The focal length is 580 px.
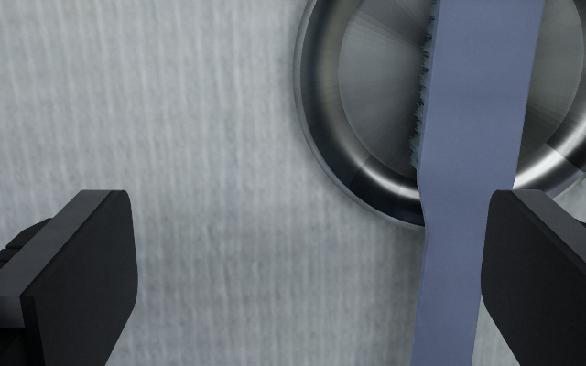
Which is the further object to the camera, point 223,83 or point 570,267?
point 223,83

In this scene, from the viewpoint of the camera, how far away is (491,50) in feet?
0.69

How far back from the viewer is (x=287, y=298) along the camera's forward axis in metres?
0.28

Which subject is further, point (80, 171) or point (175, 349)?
point (175, 349)

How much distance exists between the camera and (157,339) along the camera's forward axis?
28.8 cm

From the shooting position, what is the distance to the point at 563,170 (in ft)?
0.82

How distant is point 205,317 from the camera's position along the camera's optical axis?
0.933ft

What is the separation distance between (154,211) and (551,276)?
8.39 inches

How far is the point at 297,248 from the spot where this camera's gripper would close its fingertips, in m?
0.17

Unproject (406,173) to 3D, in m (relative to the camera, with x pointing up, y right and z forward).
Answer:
(0.004, 0.050, 0.259)

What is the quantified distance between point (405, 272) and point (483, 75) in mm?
105

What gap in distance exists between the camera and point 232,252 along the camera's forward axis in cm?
27.3

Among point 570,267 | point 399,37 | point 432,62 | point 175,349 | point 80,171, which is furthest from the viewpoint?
point 175,349

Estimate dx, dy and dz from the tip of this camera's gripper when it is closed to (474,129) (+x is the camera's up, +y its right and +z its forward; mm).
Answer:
(31, 65, 118)

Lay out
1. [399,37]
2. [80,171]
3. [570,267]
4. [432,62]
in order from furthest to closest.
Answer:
[80,171] > [399,37] > [432,62] > [570,267]

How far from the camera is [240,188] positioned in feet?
0.86

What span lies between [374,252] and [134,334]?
0.408ft

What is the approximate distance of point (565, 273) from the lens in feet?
0.24

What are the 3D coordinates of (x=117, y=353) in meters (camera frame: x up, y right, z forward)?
(-0.085, -0.088, 0.291)

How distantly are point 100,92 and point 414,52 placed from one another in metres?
0.13

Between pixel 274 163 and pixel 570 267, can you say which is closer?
pixel 570 267

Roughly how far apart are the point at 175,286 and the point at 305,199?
0.251ft

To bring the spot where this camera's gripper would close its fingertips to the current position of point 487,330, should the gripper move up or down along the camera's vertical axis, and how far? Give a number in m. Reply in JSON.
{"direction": "down", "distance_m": 0.062}

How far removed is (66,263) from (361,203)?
0.613 feet

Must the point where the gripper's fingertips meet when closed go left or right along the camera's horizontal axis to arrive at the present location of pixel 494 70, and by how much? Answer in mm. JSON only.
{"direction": "right", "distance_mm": 71}

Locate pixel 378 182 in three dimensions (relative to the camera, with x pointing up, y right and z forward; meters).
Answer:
(0.000, 0.038, 0.257)

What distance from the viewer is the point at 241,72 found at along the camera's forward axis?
0.24 m
